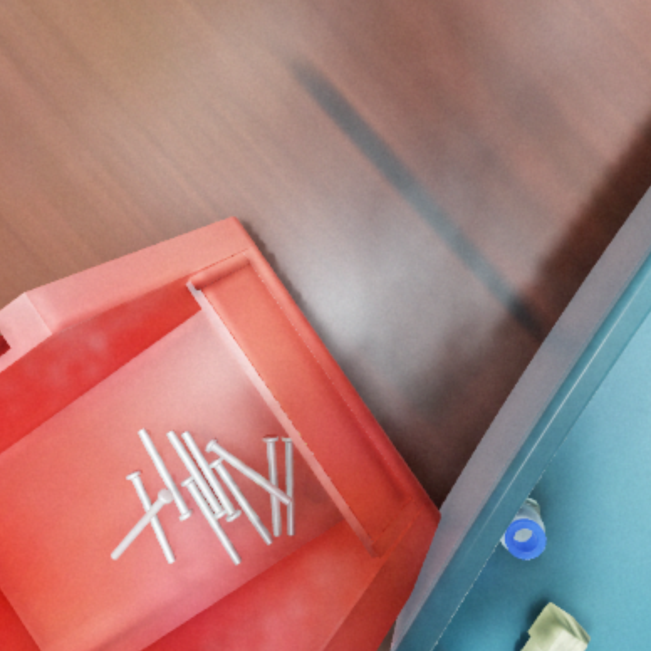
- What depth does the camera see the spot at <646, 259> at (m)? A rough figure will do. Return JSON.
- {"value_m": 0.10}
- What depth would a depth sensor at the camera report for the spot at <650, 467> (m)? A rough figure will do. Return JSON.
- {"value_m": 0.17}
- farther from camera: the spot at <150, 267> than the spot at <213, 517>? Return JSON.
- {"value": false}
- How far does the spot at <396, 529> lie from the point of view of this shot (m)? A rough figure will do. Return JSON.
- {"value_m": 0.15}
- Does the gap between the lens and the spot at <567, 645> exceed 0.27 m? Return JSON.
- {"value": false}
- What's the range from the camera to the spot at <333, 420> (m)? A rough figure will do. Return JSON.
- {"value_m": 0.16}
